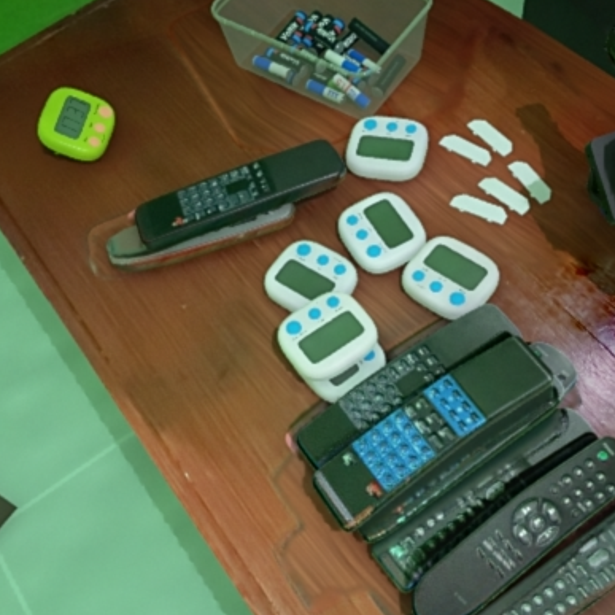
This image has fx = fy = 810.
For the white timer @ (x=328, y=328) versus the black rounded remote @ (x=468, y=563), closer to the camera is the black rounded remote.
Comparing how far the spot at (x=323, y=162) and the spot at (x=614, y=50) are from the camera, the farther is the spot at (x=323, y=162).
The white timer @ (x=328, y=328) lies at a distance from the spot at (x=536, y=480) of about 20 cm.
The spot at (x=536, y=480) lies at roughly 60 cm from the camera.
